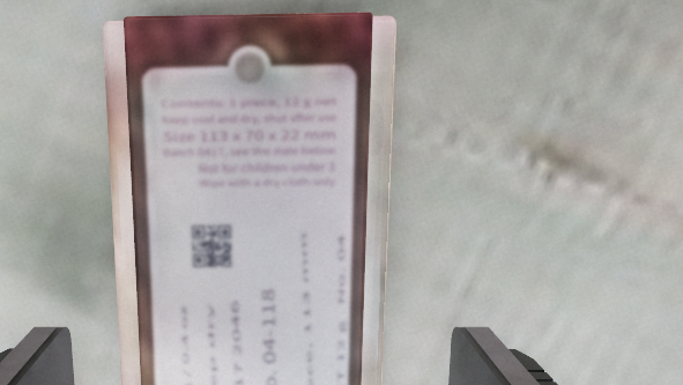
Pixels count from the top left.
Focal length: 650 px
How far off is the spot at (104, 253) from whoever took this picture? I'd estimate 167 millimeters.
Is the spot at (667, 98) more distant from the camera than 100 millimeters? yes
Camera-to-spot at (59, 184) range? Depth: 162 millimeters.
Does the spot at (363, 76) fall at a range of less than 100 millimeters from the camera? no
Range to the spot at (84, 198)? The camera is 164 millimeters from the spot at (84, 198).
